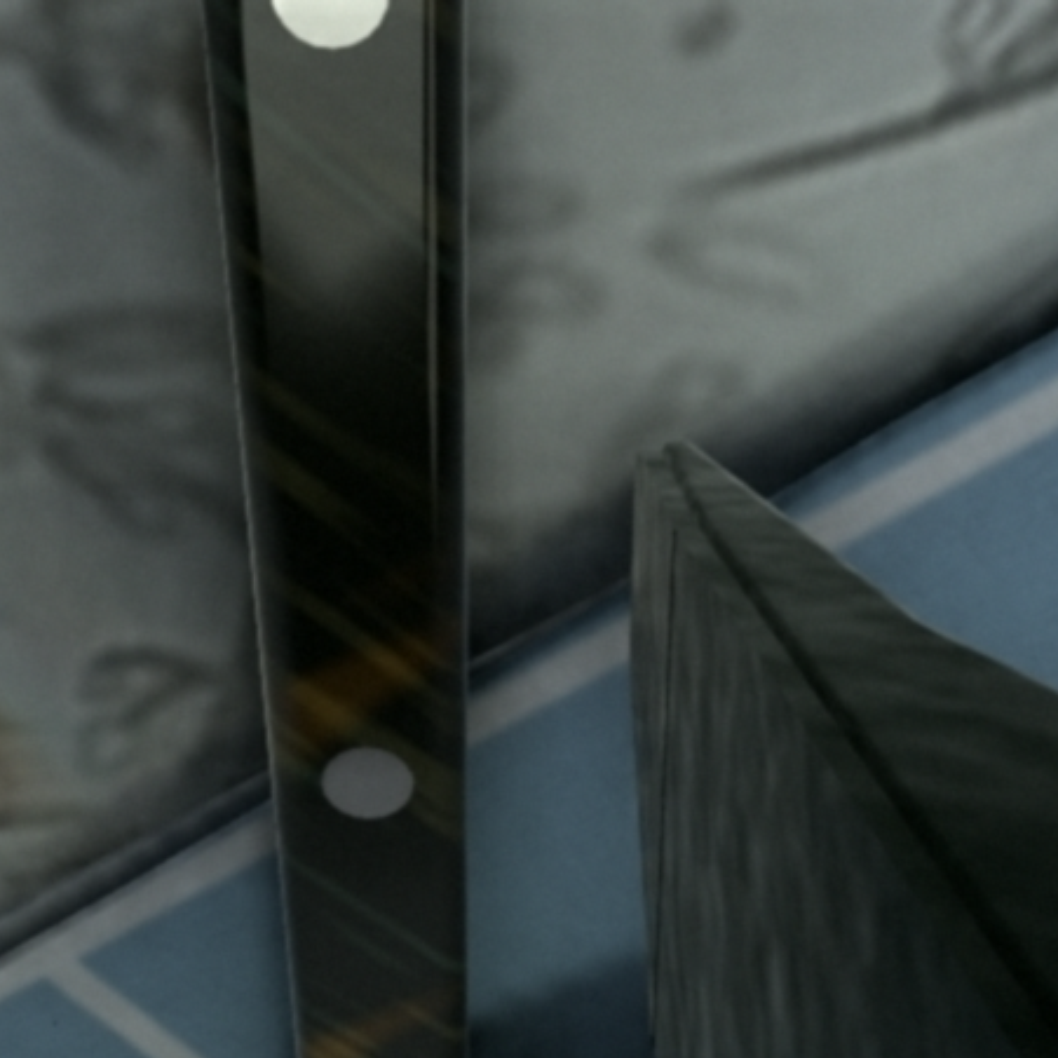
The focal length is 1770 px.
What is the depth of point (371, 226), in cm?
8.6
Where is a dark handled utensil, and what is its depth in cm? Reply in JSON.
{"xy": [385, 106], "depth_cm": 8.3}
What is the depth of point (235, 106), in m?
0.083
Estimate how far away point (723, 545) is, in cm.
7.0
